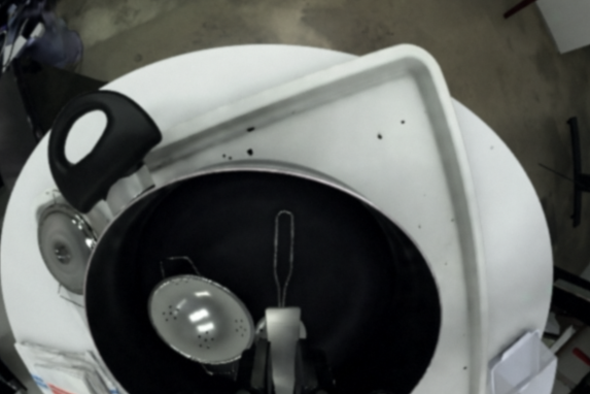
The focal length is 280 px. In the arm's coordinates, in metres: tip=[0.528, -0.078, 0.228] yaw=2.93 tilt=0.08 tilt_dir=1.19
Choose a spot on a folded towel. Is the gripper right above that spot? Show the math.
Folded towel: at (77, 392)
Going straight down, the gripper lands at: (284, 256)
Offset right in the image: about -0.284 m
Offset up in the image: about -0.234 m
Image right, in the arm's axes = (cos(yaw), sin(yaw)) = (cos(2.93), sin(2.93)) = (-0.978, 0.210)
Image up, in the arm's axes = (-sin(yaw), cos(yaw)) = (-0.210, -0.978)
Move = offset right * image right + offset up * image up = -0.284 * (-0.978, 0.210) + (-0.234) * (-0.210, -0.978) = (0.327, 0.169) m
Target = tip + move = (0.528, -0.078) + (0.327, 0.169) = (0.855, 0.091) m
Distance to move = sqrt(0.327^2 + 0.169^2) = 0.368 m
Lined up (within 0.02 m)? 0.368 >= 0.02, so no
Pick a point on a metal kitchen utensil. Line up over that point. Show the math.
Metal kitchen utensil: at (232, 332)
Going straight down, the gripper lands at: (284, 256)
Offset right in the image: about -0.048 m
Offset up in the image: about -0.075 m
Image right, in the arm's axes = (cos(yaw), sin(yaw)) = (cos(2.93), sin(2.93)) = (-0.978, 0.210)
Image up, in the arm's axes = (-sin(yaw), cos(yaw)) = (-0.210, -0.978)
Move = offset right * image right + offset up * image up = -0.048 * (-0.978, 0.210) + (-0.075) * (-0.210, -0.978) = (0.063, 0.063) m
Target = tip + move = (0.528, -0.078) + (0.063, 0.063) = (0.591, -0.015) m
Distance to move = sqrt(0.063^2 + 0.063^2) = 0.089 m
Lined up before moving (within 0.02 m)? 0.089 >= 0.02, so no
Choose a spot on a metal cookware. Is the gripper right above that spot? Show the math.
Metal cookware: at (68, 262)
Going straight down, the gripper lands at: (284, 256)
Offset right in the image: about -0.205 m
Offset up in the image: about -0.009 m
Image right, in the arm's axes = (cos(yaw), sin(yaw)) = (cos(2.93), sin(2.93)) = (-0.978, 0.210)
Image up, in the arm's axes = (-sin(yaw), cos(yaw)) = (-0.210, -0.978)
Move = offset right * image right + offset up * image up = -0.205 * (-0.978, 0.210) + (-0.009) * (-0.210, -0.978) = (0.202, -0.034) m
Target = tip + move = (0.528, -0.078) + (0.202, -0.034) = (0.730, -0.112) m
Distance to move = sqrt(0.202^2 + (-0.034)^2) = 0.205 m
Lined up (within 0.02 m)? 0.205 >= 0.02, so no
